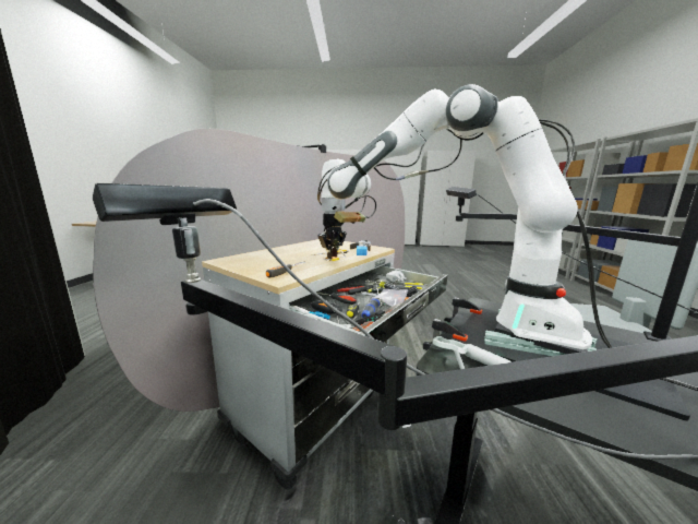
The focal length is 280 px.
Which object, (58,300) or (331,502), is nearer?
(331,502)

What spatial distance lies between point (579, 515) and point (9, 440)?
2457mm

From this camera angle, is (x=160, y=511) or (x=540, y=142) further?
(x=160, y=511)

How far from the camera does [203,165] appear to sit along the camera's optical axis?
1217 mm

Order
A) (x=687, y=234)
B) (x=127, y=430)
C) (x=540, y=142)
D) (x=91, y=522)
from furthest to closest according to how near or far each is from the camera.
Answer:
(x=127, y=430), (x=91, y=522), (x=687, y=234), (x=540, y=142)

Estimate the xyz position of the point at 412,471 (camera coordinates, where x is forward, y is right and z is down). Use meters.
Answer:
(1.179, 0.271, 0.888)

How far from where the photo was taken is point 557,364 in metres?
0.246

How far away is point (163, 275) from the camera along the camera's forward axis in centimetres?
115.7

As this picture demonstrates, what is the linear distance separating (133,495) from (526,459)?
1.634 meters

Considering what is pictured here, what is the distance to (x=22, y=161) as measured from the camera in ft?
4.903

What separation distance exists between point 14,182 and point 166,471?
64.34 inches

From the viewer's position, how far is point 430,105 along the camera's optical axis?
0.763 m

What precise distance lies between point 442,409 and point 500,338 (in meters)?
0.656

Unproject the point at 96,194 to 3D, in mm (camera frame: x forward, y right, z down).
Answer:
(316, -288, -76)

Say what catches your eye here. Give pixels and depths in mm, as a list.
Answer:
- open drawer [392, 322]: 809 mm

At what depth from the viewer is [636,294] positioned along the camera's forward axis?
158.7 cm

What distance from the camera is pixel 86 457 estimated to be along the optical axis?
121.7 cm

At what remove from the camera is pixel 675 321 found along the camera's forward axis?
4.493ft
